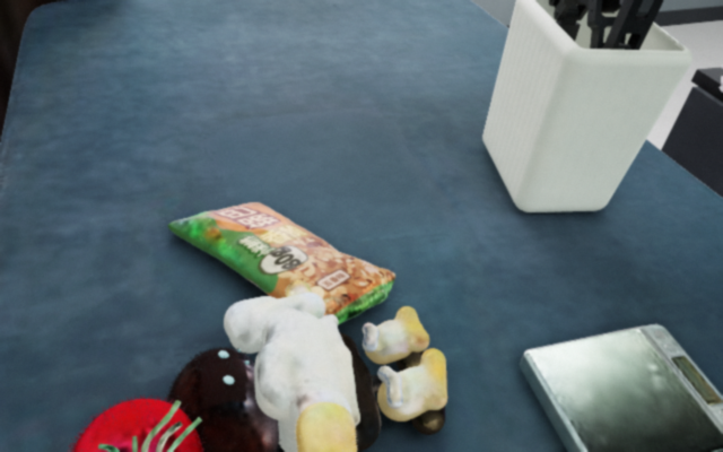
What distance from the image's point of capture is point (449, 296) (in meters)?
0.468

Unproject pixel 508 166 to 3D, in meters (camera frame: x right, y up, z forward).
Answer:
(0.148, 0.059, 0.565)

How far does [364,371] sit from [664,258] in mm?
330

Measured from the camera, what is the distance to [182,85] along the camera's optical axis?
0.701 metres

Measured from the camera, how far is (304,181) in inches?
22.50

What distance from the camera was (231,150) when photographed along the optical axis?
602 mm

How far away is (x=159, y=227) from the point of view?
1.655 ft

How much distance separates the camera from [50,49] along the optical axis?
747 mm

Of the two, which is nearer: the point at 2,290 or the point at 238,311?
the point at 238,311

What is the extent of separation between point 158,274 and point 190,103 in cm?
28.0

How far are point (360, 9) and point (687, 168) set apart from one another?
56.6cm

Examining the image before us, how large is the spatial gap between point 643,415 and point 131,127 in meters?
0.558

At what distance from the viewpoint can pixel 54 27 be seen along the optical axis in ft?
2.616

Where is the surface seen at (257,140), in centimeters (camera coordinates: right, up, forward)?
(-11.5, 9.4, 62.0)

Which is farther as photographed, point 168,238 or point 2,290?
point 168,238

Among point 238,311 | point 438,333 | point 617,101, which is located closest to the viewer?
point 238,311

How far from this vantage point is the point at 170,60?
74.8 centimetres
